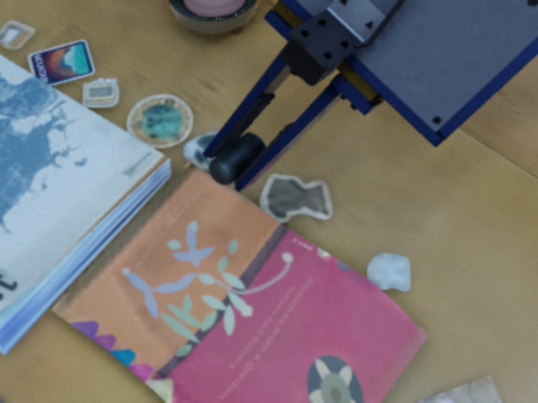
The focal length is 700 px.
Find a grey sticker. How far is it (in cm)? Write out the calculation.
Pixel: (276, 202)
Endpoints: (260, 198), (330, 198)
Apparent size = 330 − 260 = 70 px
Physical size ≈ 5.9 cm
Depth = focal length × physical size / apparent size = 700 × 5.9 / 70 = 59.0 cm
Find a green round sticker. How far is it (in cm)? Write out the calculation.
Pixel: (174, 126)
Endpoints: (127, 121), (193, 121)
Apparent size = 193 − 127 = 66 px
Physical size ≈ 6.1 cm
Depth = focal length × physical size / apparent size = 700 × 6.1 / 66 = 64.7 cm
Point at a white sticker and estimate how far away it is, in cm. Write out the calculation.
Pixel: (399, 269)
Endpoints: (367, 272), (410, 272)
Apparent size = 410 − 367 = 43 px
Physical size ≈ 3.3 cm
Depth = focal length × physical size / apparent size = 700 × 3.3 / 43 = 53.7 cm
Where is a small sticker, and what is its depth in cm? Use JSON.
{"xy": [14, 32], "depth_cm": 72.1}
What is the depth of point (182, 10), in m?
0.674
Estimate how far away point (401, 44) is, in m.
0.354
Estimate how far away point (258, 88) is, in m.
0.403
